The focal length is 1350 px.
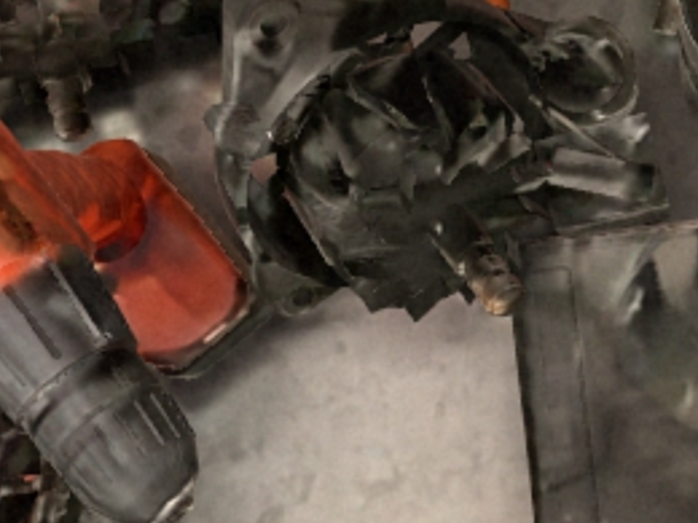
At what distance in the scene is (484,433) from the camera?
56.5cm

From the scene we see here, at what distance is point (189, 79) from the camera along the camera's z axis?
613mm

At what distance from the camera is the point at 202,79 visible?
61.2 centimetres

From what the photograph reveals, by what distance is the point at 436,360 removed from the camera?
0.57m

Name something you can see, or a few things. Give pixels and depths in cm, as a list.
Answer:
- orange cordless drill (63,328): 38.7 cm

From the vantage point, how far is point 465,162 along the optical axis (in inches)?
17.89

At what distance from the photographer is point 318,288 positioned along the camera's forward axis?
55.5 cm

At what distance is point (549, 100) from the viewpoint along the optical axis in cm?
50.4

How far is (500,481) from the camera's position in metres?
0.56

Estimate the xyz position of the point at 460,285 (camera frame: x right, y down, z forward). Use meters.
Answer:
(0.043, 0.009, 0.516)

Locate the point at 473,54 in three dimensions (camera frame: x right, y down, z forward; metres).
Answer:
(0.050, -0.083, 0.535)
